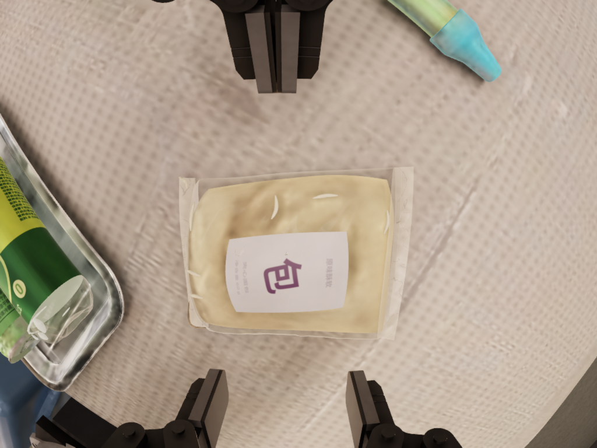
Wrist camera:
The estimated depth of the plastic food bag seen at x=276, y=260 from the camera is 15.2 centimeters.
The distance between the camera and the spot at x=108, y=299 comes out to 19.9 centimeters.
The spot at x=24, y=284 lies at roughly 14.2 centimeters from the camera.
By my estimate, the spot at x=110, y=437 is 7.8 centimeters from the camera.
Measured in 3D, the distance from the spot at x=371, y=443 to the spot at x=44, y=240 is 22.7 centimeters.
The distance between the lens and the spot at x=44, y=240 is 16.6 centimeters.
